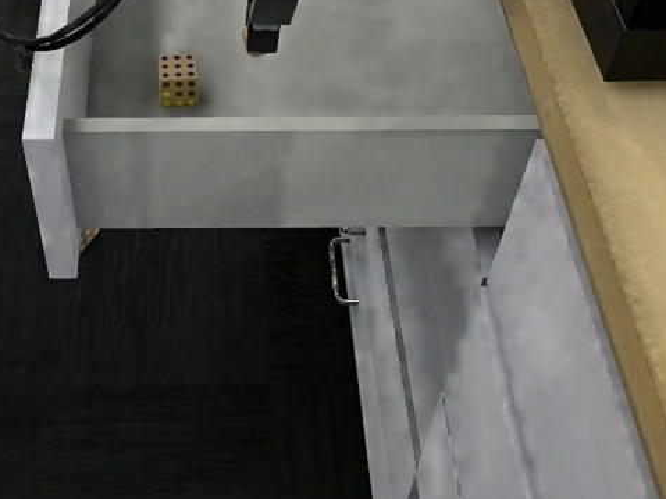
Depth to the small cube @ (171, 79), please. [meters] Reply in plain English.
The depth of the small cube @ (171, 79) is 0.742 m.
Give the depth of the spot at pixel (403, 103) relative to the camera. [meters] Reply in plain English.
The spot at pixel (403, 103) appears at a camera distance of 0.790 m.
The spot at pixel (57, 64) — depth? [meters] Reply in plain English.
In this image, the depth of the spot at pixel (57, 64) is roughly 0.621 m.
